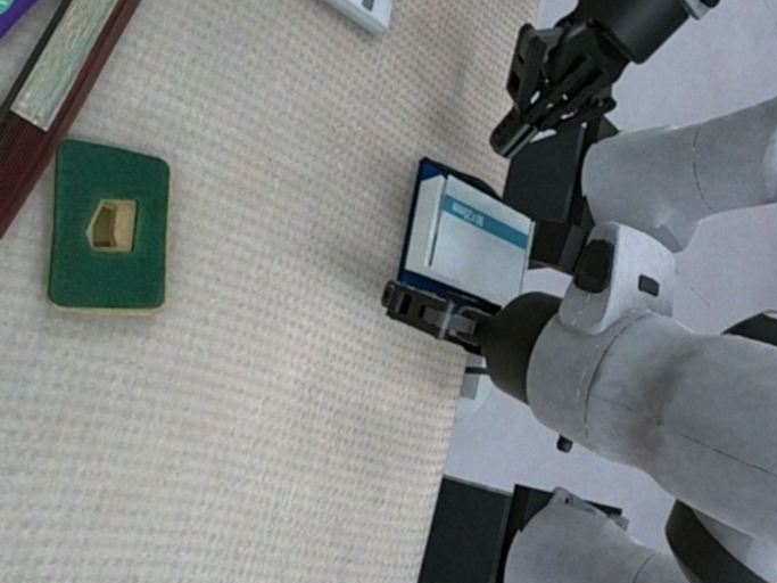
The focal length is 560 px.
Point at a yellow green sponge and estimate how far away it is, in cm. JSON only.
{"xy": [108, 270], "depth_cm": 37.0}
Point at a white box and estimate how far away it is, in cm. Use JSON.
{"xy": [466, 237], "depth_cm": 55.4}
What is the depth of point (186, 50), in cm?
43.5
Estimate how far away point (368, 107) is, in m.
0.544
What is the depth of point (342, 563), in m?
0.515
